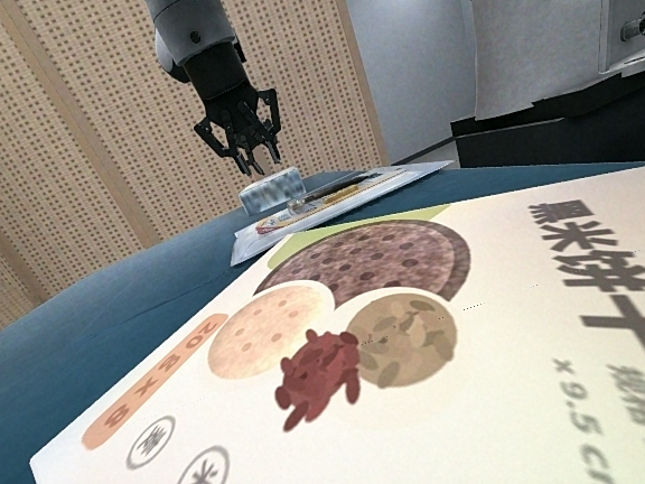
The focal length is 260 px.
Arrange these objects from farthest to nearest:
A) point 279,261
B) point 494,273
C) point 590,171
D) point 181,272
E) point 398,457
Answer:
point 181,272
point 590,171
point 279,261
point 494,273
point 398,457

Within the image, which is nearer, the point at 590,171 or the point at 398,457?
the point at 398,457

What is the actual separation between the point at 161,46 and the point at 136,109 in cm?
48.2

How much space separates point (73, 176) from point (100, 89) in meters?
0.310

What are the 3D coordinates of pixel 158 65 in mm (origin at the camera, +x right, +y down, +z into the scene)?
(-558, -585, 793)

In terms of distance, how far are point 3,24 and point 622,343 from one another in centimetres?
134.2

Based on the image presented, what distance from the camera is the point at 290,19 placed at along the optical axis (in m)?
0.870

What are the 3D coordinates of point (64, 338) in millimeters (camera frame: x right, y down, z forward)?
(-264, 99, 229)

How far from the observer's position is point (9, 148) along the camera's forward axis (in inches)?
29.12

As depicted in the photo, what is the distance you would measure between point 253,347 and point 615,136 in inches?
17.85

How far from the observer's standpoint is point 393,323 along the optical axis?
0.154ft

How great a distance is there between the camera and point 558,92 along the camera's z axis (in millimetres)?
308

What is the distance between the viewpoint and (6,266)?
0.796 m

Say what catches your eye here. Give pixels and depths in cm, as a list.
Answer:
- white plastic packet (254, 240): 26.6 cm
- razor blister pack (323, 195): 32.0 cm

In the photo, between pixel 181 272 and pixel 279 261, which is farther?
pixel 181 272

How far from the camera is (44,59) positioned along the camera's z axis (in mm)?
698

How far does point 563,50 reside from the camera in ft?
0.974

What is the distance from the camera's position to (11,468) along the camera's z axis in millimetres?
99
